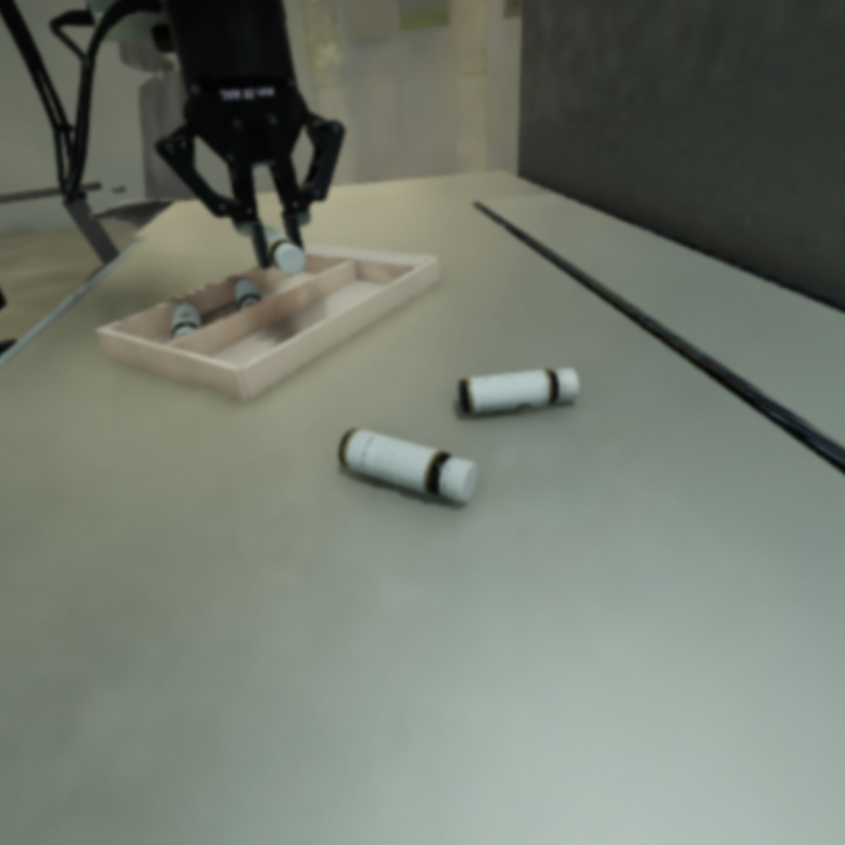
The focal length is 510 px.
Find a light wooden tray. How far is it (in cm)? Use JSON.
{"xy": [307, 301], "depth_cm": 52.9}
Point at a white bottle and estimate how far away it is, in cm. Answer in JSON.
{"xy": [417, 467], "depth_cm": 26.7}
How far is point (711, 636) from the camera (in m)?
0.200
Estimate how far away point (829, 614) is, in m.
0.205
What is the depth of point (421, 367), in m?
0.405
